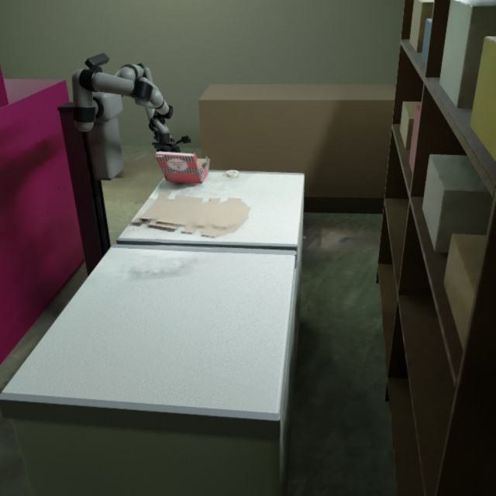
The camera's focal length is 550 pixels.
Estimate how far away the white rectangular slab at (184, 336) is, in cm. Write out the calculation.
Physical span: about 69.8 cm
Edges: (51, 326), (287, 345)
Apparent span = sqrt((287 - 51)^2 + (345 - 326)^2) = 237 px
Depth = focal length * physical span / apparent span = 550 * 69.8 / 237 = 162.0 cm
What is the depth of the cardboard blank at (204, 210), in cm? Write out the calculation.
Physical span: about 43.8 cm
Edges: (149, 206), (247, 214)
Apparent span = sqrt((247 - 149)^2 + (214 - 206)^2) = 98 px
Depth = focal length * physical span / apparent span = 550 * 43.8 / 98 = 245.8 cm
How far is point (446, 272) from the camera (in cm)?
146.6
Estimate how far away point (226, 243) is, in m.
2.089
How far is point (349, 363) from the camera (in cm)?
277.0
